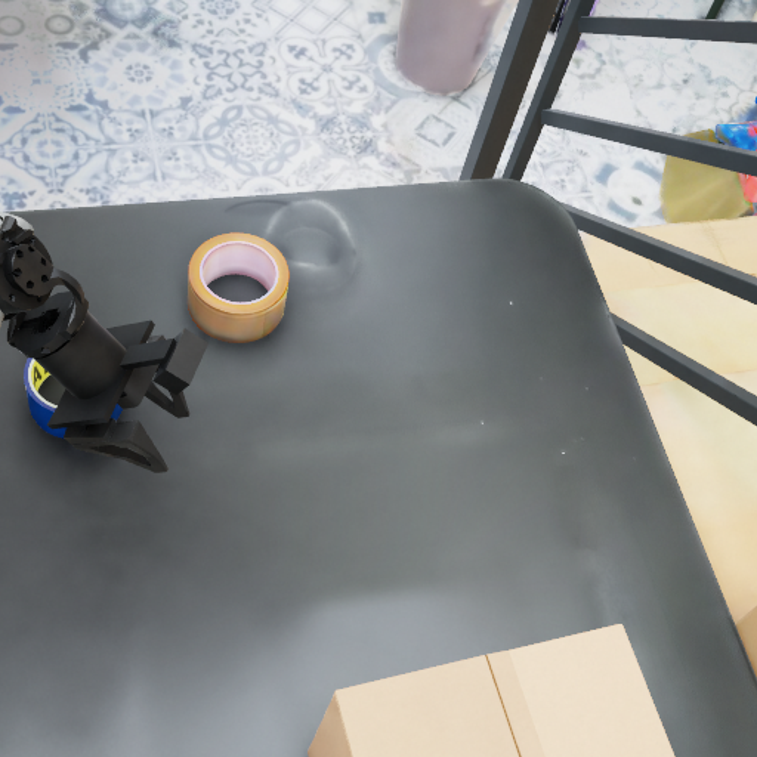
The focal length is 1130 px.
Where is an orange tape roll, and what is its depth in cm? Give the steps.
Location: (241, 258)
Edge pixels: (238, 233), (238, 342)
Span in pixels = 342 - 233 = 109 px
Real span ≈ 11.3 cm
Depth = focal length · real span / span in pixels = 1130 · 11.3 / 109 = 117.1 cm
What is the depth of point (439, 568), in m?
1.079
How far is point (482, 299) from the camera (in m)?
1.251
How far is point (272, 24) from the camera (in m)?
2.443
